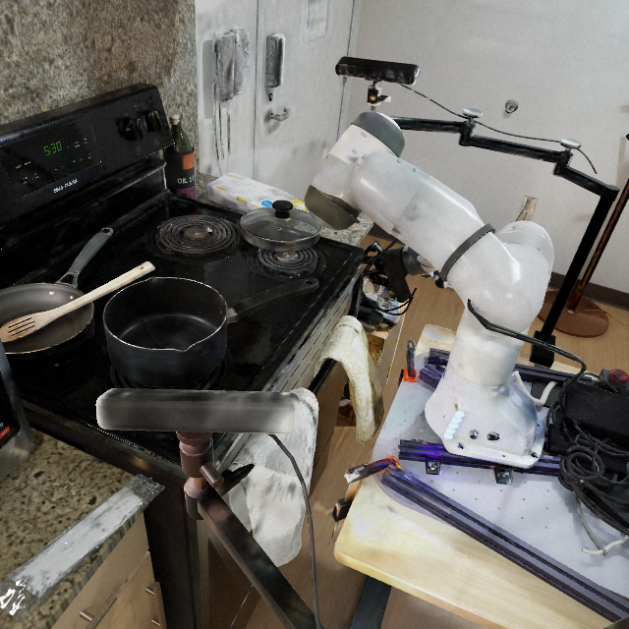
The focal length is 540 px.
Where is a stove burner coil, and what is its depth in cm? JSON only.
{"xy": [198, 236], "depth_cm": 130.4}
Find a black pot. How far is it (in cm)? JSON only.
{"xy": [178, 312], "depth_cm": 103.7}
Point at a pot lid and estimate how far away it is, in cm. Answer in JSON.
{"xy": [274, 220], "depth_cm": 130.5}
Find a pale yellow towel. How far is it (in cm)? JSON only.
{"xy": [342, 346], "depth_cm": 113.1}
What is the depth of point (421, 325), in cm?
264.1
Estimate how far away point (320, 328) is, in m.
1.157
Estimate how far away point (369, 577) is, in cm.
154.1
